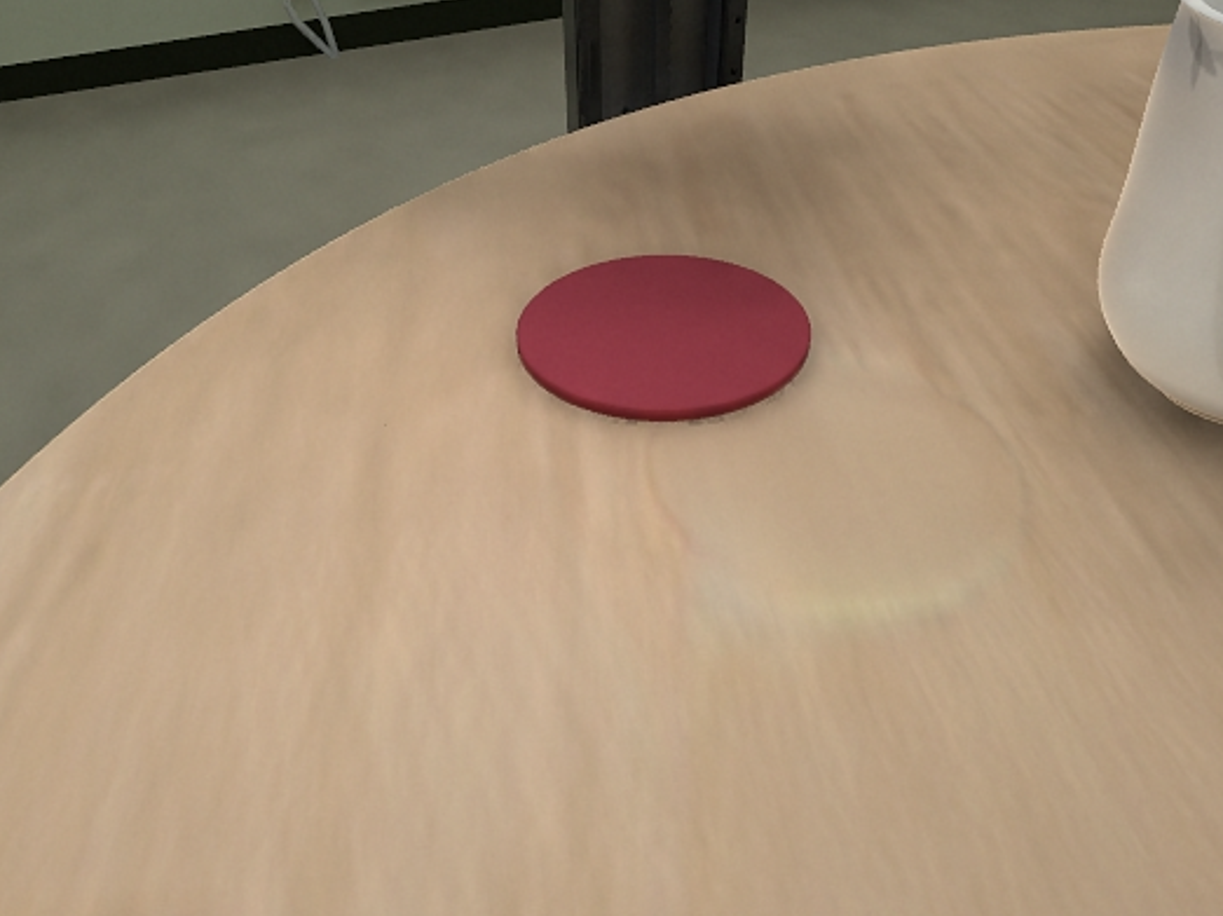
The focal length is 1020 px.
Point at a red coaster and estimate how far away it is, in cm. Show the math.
Location: (643, 322)
Endpoints: (515, 338), (810, 338)
Span in the image = 810 − 515 = 295 px
Actual span ≈ 9.1 cm
Distance = focal length × actual span ÷ span in the image = 1020 × 9.1 ÷ 295 = 31.5 cm
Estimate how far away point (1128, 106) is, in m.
0.442
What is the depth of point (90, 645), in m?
0.243
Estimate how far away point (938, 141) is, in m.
0.428
